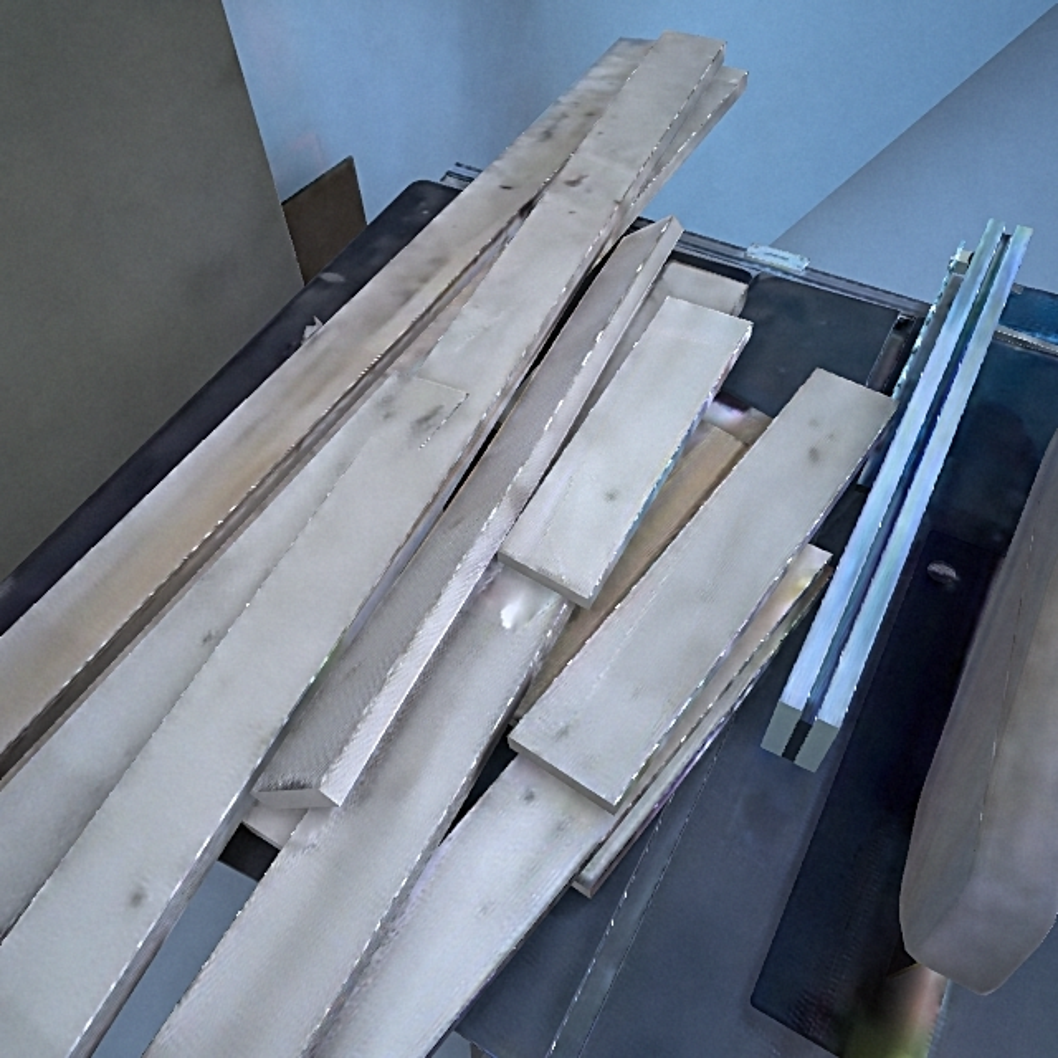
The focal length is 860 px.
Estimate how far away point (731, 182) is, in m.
1.656
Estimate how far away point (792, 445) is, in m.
0.536
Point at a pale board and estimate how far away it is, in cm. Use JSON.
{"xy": [468, 910], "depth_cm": 40.7}
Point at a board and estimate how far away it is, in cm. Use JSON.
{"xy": [673, 777], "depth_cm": 44.7}
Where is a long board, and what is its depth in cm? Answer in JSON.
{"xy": [718, 96], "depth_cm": 79.7}
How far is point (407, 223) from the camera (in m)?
0.768
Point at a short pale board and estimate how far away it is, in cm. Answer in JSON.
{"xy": [663, 407], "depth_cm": 54.1}
